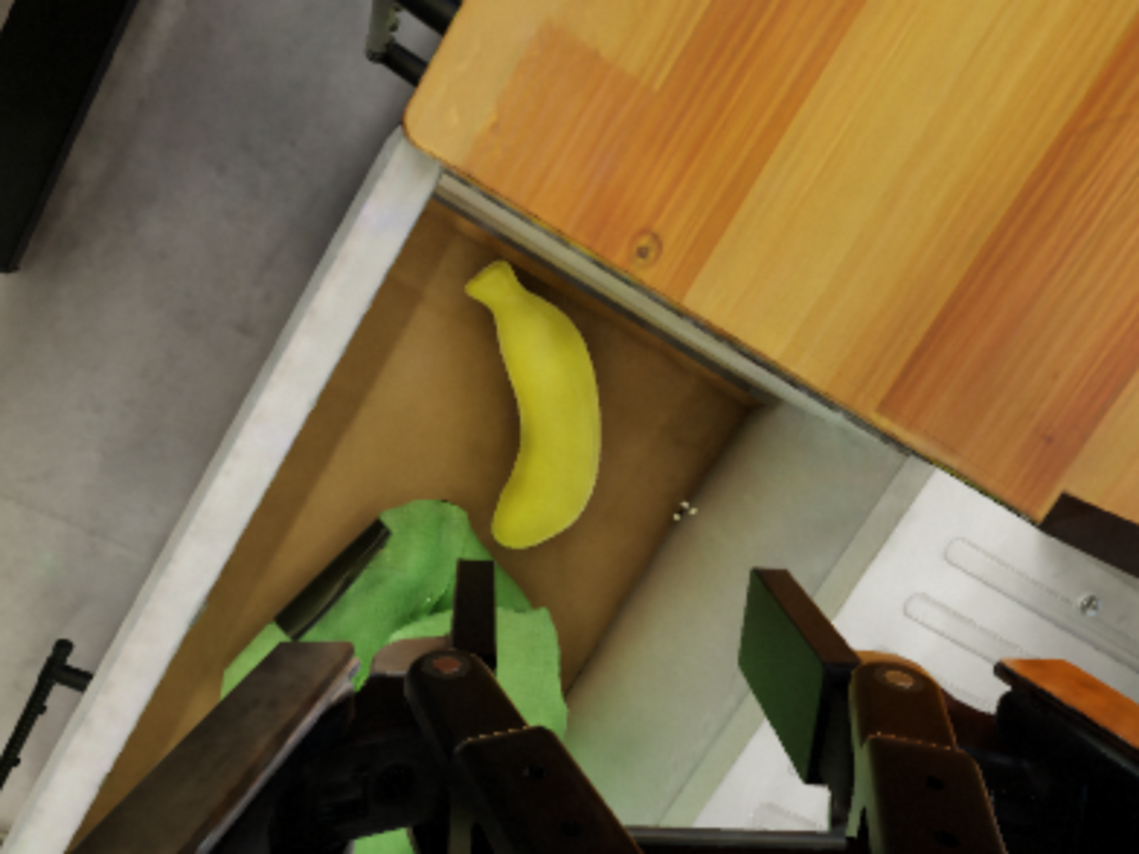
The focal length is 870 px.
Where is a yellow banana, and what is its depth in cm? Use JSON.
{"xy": [538, 355], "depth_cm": 26.2}
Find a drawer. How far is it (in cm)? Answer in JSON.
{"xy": [59, 669], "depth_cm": 62.5}
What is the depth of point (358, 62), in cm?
70.9
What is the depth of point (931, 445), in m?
0.225
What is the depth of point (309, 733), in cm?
10.6
